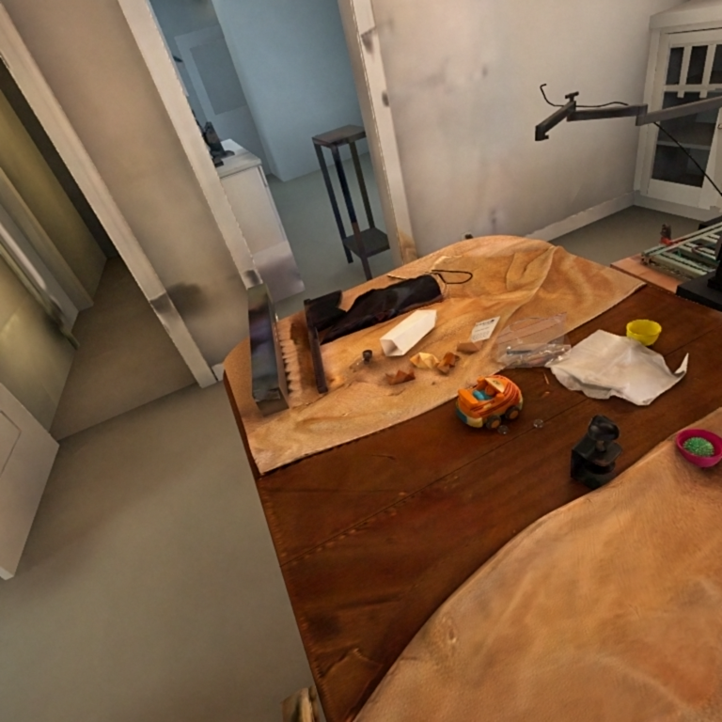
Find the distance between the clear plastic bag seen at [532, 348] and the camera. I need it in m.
0.914 m

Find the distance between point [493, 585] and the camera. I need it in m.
0.568 m

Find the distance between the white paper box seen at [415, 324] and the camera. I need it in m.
1.023 m

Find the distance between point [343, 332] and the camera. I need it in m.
1.170 m

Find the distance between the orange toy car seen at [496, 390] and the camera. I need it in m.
0.815 m

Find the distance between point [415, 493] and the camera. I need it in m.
0.749 m

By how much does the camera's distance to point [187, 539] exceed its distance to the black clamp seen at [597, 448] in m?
1.066 m

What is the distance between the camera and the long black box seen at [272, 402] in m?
0.971 m

